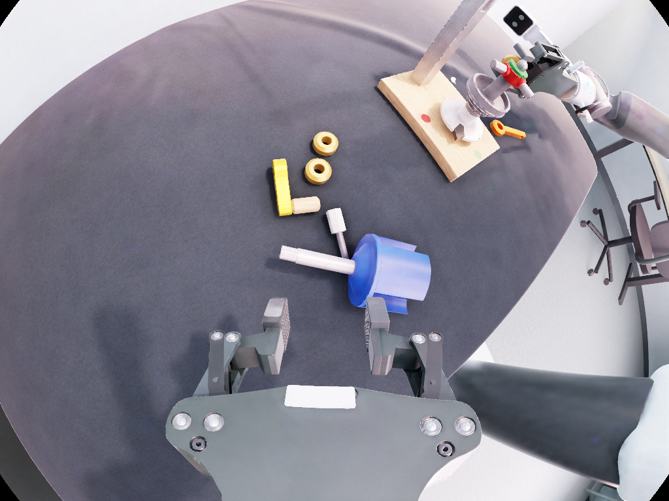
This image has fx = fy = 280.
**Question:** how far apart the tulip joint housing near <377, 254> and the roller near <324, 135>
Tell me briefly.
**Answer:** Just about 140 mm.

**Question:** i need the depth for the pin near <336, 227>
Tell me briefly.
**Answer:** Estimated at 250 mm.

**Question:** Where along the depth axis is the orange rod near <495, 126>, counting from the camera? Tell me briefly.
**Answer:** The depth is 336 mm.

**Question:** At what distance from the camera does point <193, 138> appear? Tell me briefly.
**Answer:** The depth is 246 mm.

